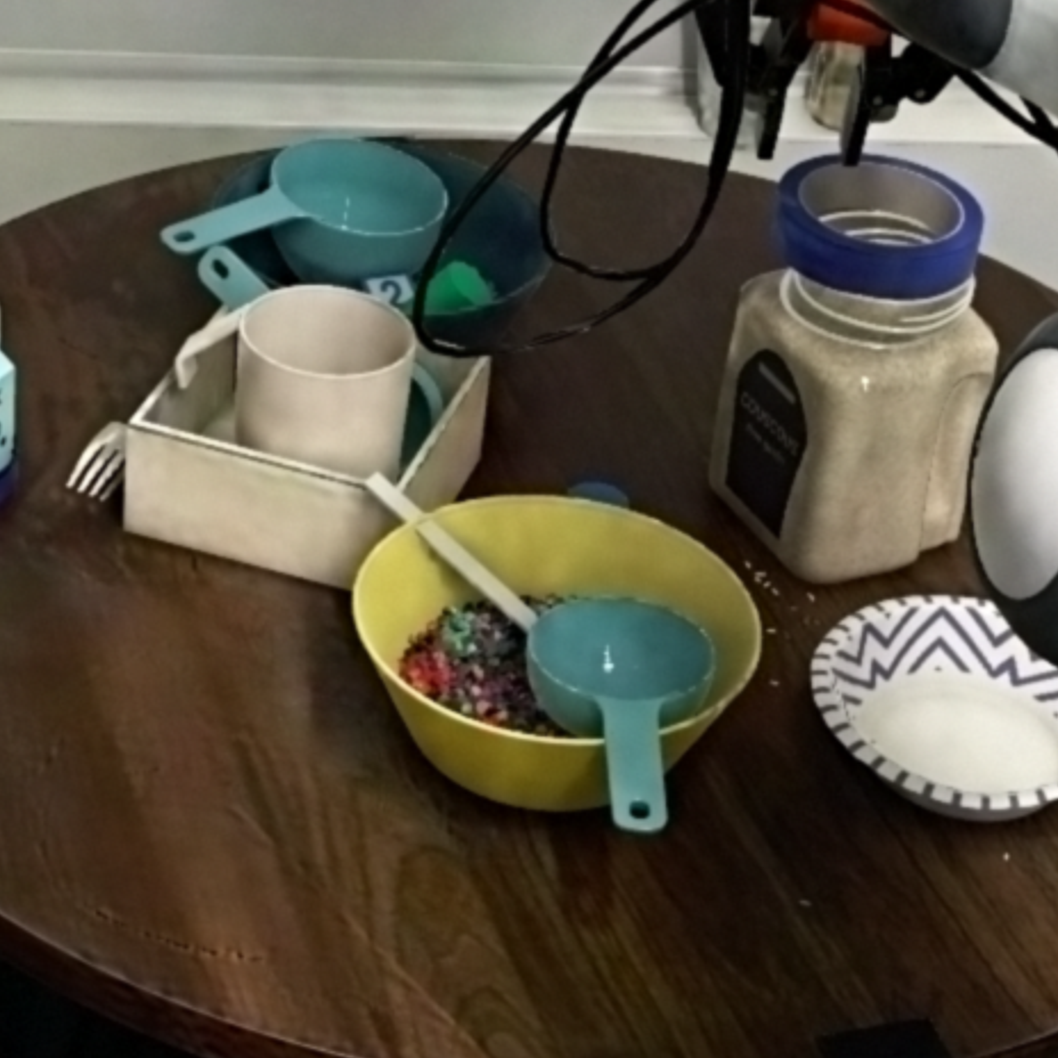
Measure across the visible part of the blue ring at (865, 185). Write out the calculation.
True size ≈ 9.7 cm
Edges: (775, 207), (980, 245)
Apparent size = sqrt((980 - 775)^2 + (245 - 207)^2) = 208 px
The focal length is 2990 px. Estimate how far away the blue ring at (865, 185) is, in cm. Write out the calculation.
Depth = focal length * true size / apparent size = 2990 * 9.7 / 208 = 139.4 cm
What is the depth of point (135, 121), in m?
2.103
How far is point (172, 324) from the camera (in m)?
1.537
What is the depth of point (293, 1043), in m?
1.150
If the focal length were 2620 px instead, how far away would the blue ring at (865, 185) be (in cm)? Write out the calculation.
Depth = focal length * true size / apparent size = 2620 * 9.7 / 208 = 122.2 cm
